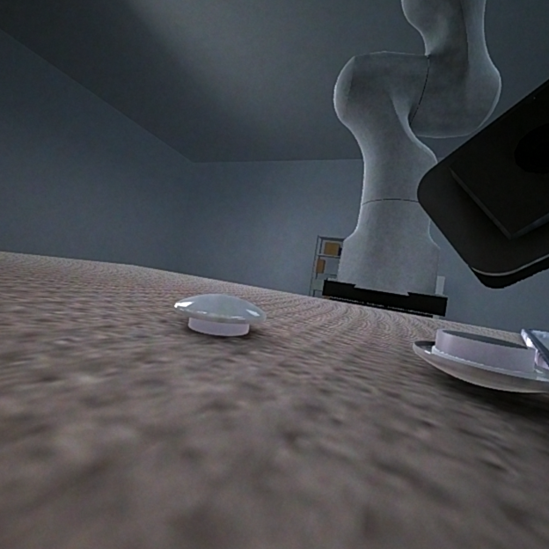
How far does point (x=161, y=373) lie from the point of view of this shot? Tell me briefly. Roughly 0.05 m from the viewpoint.
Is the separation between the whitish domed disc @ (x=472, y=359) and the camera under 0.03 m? Nope.
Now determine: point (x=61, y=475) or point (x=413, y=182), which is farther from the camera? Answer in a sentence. Point (x=413, y=182) sits farther back.
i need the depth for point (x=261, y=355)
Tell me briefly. 0.06 m from the camera.
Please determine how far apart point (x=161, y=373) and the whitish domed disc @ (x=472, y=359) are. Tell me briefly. Around 0.06 m.
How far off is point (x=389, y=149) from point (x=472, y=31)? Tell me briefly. Roughly 0.18 m in a straight line.
